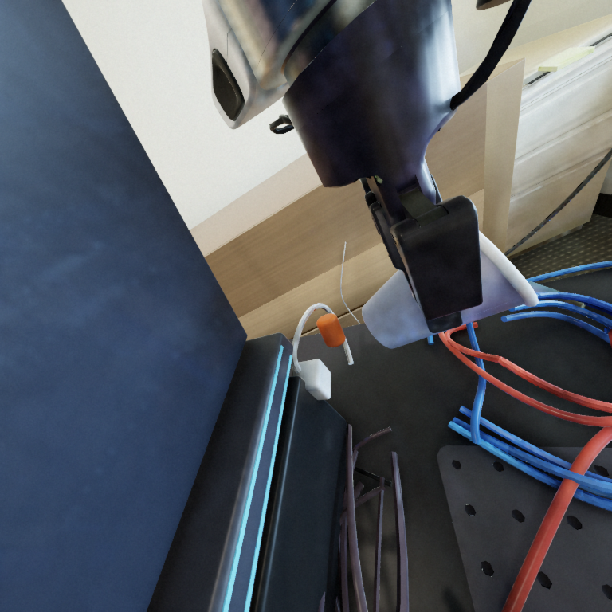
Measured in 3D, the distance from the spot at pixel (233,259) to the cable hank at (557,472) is twenty-nine inches.
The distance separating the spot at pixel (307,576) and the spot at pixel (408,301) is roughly seven inches.
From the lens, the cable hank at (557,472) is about five inches away.
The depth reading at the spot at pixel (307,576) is five inches.
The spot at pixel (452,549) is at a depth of six inches.
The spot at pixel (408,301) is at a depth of seven inches.
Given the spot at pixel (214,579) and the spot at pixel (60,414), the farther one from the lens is the spot at pixel (214,579).
